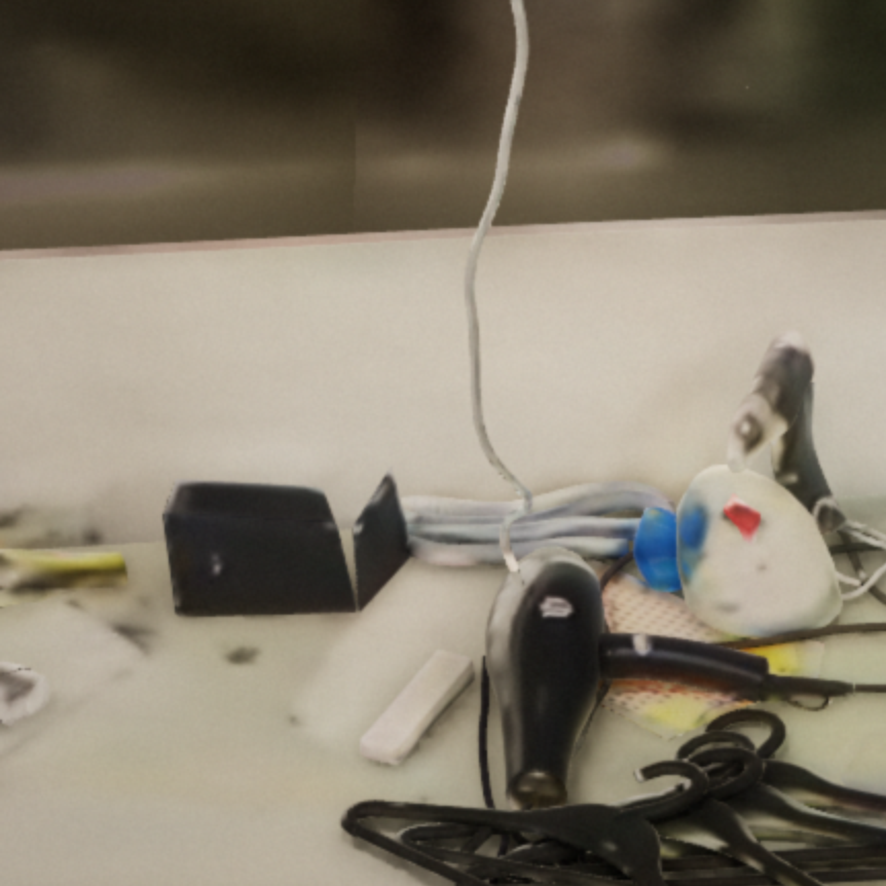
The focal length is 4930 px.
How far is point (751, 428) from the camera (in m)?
3.95
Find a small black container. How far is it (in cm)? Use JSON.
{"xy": [251, 525], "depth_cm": 405.4}
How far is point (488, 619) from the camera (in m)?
3.97
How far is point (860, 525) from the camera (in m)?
4.14
